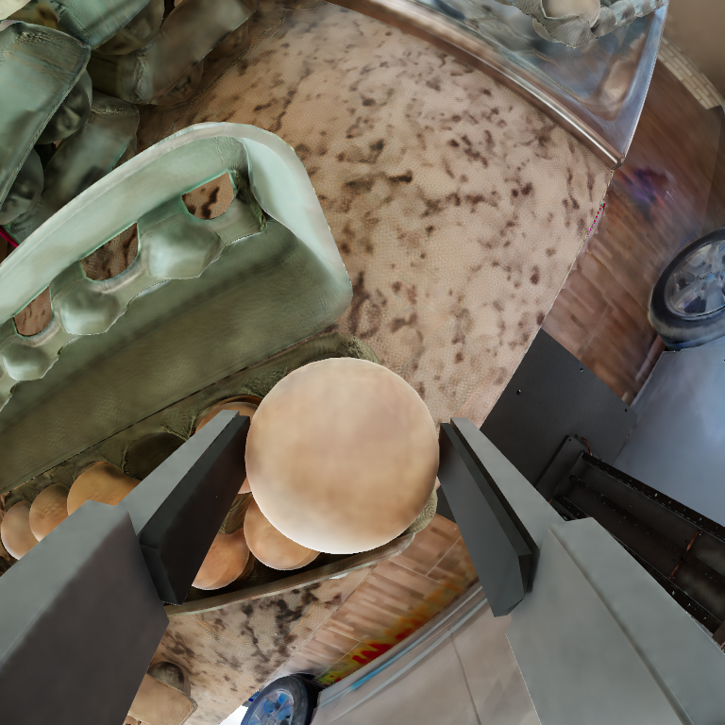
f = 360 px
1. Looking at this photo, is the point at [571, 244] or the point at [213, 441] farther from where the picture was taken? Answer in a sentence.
That's the point at [571, 244].
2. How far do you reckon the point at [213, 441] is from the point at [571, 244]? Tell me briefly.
Roughly 22.7 cm.
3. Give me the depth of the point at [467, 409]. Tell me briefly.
Somewhere near 20.1 cm.
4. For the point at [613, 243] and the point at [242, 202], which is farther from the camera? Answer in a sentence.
The point at [613, 243] sits farther back.
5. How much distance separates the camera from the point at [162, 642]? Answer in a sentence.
I'd say 20.9 cm.
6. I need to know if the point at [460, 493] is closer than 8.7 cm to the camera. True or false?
True
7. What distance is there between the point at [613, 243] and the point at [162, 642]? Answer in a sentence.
I get 165.2 cm.
